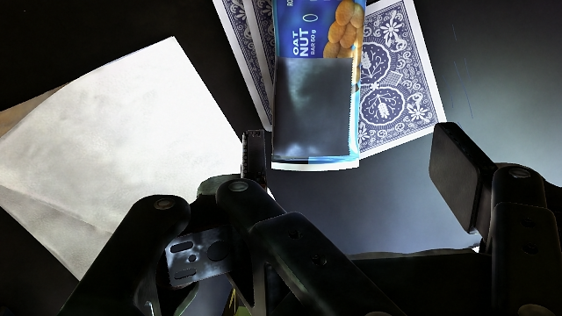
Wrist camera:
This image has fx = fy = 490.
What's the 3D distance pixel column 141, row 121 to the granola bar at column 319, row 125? 4.0 inches
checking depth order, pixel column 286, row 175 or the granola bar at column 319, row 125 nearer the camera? The granola bar at column 319, row 125
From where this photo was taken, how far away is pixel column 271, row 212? 4.5 inches
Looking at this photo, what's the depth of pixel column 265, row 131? 11.7 inches
